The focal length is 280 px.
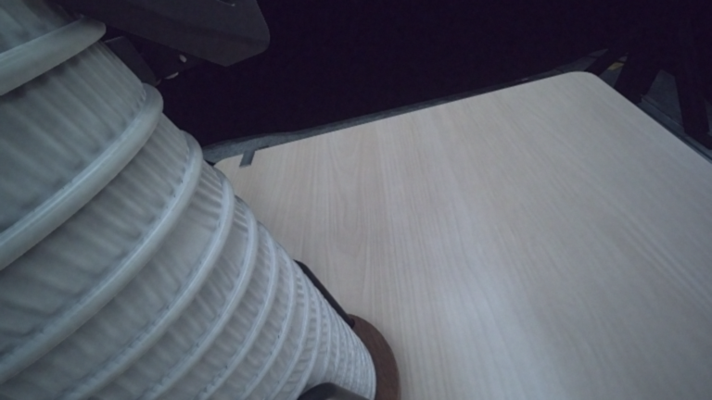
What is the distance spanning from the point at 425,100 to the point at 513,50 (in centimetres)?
44.0

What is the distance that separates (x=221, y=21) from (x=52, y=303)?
75 mm

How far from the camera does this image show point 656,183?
263 mm

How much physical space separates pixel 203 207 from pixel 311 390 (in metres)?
0.088

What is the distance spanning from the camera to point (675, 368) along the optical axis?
18.2cm

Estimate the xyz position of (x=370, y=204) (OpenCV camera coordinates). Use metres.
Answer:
(0.017, 0.005, 0.339)

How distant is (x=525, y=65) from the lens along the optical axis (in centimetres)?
134.7

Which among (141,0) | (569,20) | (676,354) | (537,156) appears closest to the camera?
(141,0)

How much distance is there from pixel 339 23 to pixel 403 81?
0.401 metres

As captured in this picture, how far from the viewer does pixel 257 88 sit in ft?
4.798

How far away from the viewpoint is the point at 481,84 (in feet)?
4.644

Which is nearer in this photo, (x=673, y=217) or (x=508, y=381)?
(x=508, y=381)

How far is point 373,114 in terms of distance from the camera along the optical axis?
1.592 m

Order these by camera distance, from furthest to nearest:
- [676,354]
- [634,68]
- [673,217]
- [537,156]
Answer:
1. [634,68]
2. [537,156]
3. [673,217]
4. [676,354]

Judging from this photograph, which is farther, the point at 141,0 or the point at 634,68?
the point at 634,68

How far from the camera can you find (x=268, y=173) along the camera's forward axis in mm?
433

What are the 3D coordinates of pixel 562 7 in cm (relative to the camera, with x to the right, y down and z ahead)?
(86.6, -80.7, 117.1)

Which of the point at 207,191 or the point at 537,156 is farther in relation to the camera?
the point at 537,156

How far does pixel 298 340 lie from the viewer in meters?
0.107

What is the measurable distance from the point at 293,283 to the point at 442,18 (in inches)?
55.41

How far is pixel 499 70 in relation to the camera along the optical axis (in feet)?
4.469

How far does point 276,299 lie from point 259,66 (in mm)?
1501

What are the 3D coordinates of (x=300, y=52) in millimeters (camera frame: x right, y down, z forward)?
(-258, -691, 1304)
